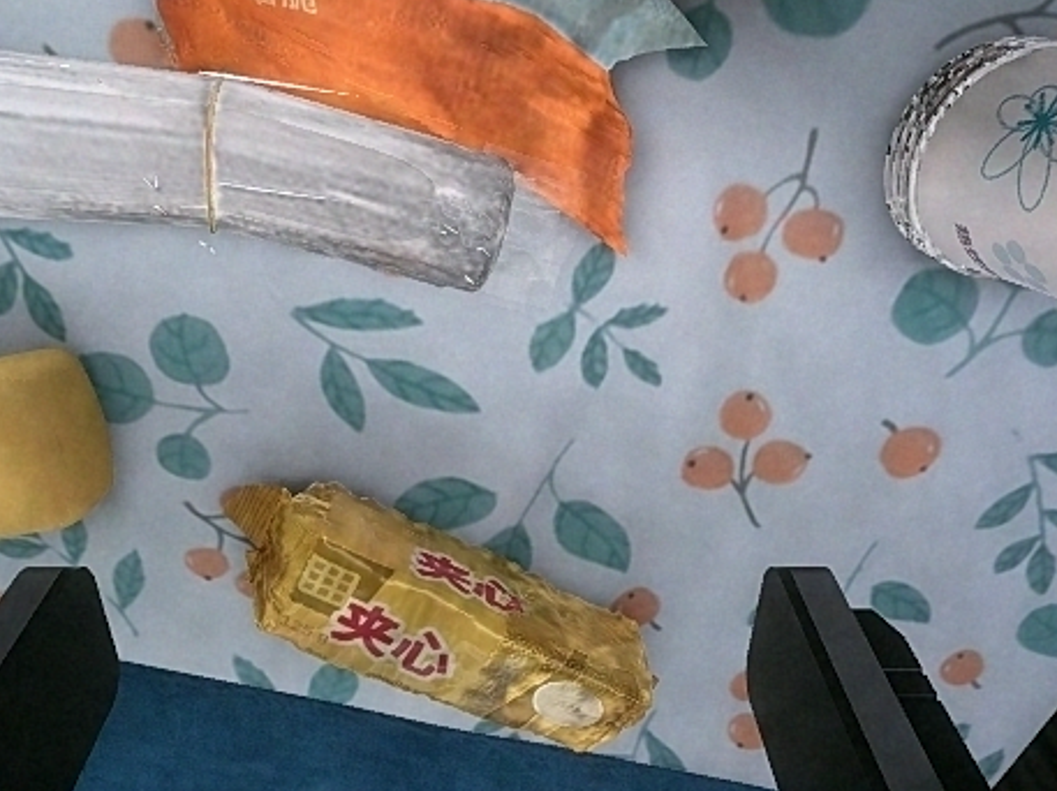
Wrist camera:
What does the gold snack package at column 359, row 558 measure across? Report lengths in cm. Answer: 6.6
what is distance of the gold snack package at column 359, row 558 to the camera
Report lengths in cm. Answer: 34.9
